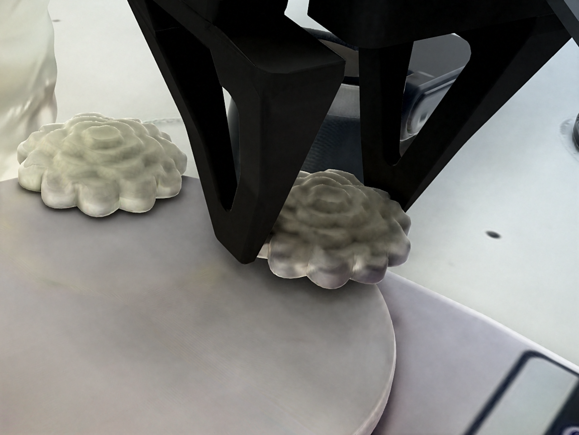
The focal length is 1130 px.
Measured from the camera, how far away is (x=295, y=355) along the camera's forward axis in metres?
0.273

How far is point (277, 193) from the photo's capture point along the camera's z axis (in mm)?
264

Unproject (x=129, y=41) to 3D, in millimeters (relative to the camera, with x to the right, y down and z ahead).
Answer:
(-70, -77, 494)

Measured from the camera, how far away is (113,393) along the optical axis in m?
0.254

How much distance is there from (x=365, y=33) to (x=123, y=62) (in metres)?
0.260

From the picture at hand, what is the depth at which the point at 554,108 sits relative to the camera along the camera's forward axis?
0.491 metres

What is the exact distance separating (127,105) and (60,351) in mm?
197

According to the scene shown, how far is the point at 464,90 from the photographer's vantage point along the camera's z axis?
0.928 feet

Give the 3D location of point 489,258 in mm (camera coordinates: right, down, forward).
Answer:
(69, 14, 387)

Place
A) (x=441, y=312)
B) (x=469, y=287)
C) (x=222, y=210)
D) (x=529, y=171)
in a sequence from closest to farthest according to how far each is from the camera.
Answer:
1. (x=222, y=210)
2. (x=441, y=312)
3. (x=469, y=287)
4. (x=529, y=171)

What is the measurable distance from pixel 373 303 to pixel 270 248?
31 mm

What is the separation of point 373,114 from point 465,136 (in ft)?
0.104

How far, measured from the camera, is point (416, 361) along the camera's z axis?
29.4 cm

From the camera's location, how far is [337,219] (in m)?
0.292

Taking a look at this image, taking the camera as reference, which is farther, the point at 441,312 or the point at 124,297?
the point at 441,312

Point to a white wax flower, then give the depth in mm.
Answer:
(64, 160), 314 mm

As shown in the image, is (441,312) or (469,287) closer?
(441,312)

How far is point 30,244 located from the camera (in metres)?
0.297
